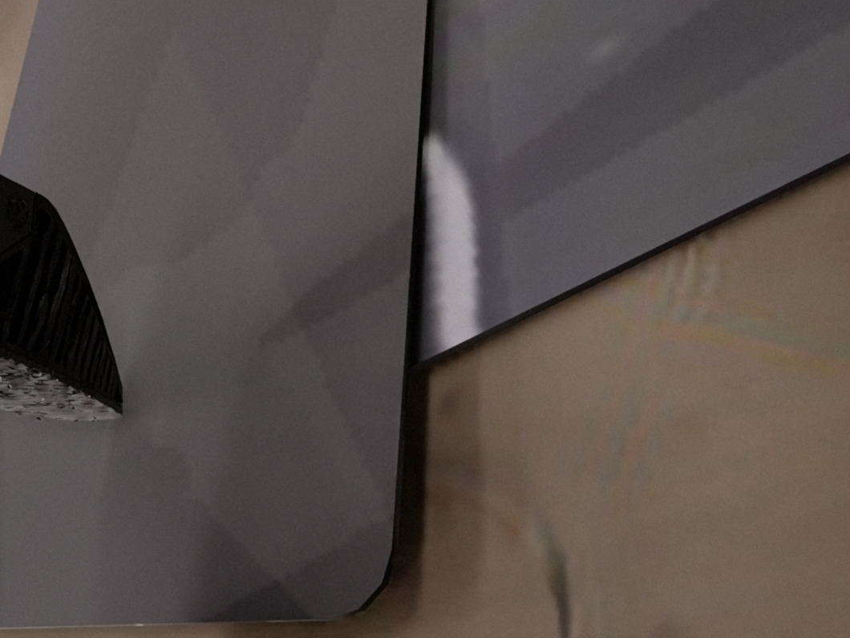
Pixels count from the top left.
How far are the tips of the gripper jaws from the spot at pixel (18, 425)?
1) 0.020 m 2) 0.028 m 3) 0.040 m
3
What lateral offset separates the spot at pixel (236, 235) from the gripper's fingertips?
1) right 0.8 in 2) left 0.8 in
1
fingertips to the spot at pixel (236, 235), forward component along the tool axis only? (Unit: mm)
7 mm
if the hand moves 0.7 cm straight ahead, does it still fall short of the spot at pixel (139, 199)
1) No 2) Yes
2
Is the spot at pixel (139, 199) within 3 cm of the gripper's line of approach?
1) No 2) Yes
1
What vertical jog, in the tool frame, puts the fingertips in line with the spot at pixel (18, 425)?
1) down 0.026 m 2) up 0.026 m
2
